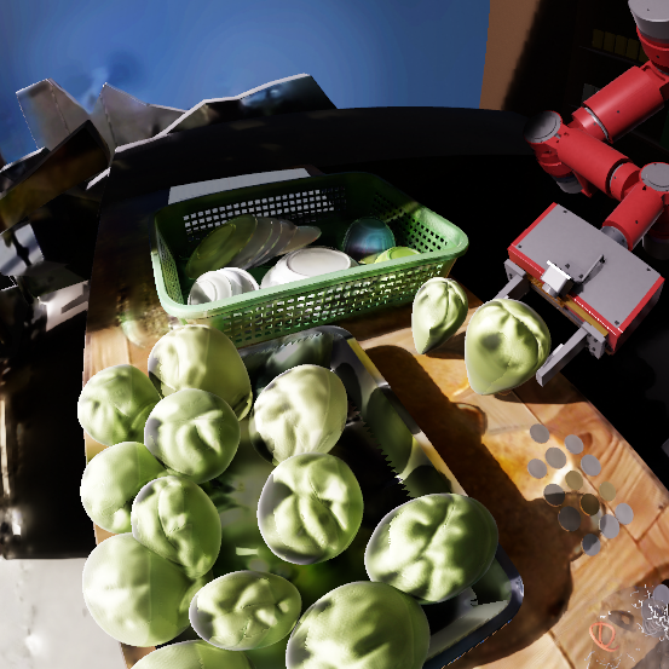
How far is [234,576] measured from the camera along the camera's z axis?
18.8cm

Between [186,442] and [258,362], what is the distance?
15.8 centimetres

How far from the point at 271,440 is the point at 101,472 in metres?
0.12

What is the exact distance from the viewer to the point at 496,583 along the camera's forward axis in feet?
0.79

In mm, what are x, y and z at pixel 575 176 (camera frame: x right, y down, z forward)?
(420, -277, 570)

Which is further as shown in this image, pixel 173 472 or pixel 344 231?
pixel 344 231

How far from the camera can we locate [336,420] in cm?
28.4

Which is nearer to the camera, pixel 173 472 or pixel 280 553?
pixel 280 553

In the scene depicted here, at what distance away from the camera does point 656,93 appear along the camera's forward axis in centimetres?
41.0

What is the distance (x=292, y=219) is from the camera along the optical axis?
660mm

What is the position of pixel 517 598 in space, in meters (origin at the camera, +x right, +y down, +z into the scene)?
(0.133, 0.186, 0.221)

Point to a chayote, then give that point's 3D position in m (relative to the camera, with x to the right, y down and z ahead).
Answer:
(503, 347), at (0.144, 0.010, 0.318)

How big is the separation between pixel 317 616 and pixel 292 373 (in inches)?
6.73

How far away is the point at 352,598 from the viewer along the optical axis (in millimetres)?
179

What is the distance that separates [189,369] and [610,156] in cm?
56.0

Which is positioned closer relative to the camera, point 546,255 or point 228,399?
point 228,399

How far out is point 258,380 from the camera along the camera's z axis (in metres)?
0.41

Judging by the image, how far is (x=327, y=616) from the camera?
0.17 meters

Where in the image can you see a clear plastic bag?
(628, 668)
